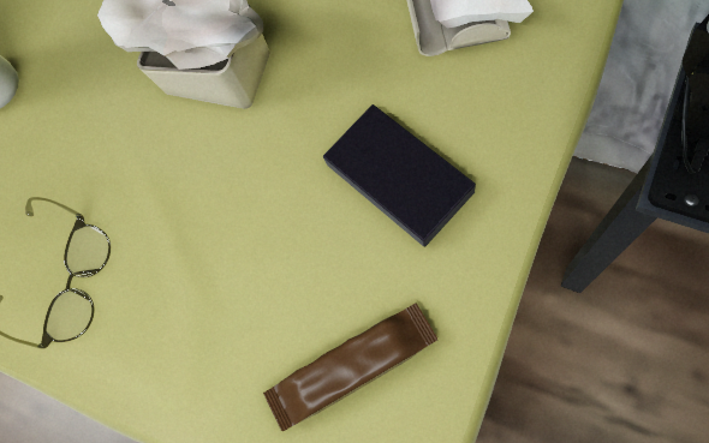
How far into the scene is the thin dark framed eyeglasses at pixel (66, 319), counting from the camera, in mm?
Approximately 664 mm

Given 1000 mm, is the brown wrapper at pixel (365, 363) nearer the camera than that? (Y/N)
Y

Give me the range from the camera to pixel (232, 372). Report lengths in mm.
Approximately 625 mm

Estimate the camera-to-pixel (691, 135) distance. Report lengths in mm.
Approximately 587 mm

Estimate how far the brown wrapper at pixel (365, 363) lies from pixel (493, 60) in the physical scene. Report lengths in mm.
Approximately 351 mm

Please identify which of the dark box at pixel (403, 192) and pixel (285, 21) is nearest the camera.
The dark box at pixel (403, 192)

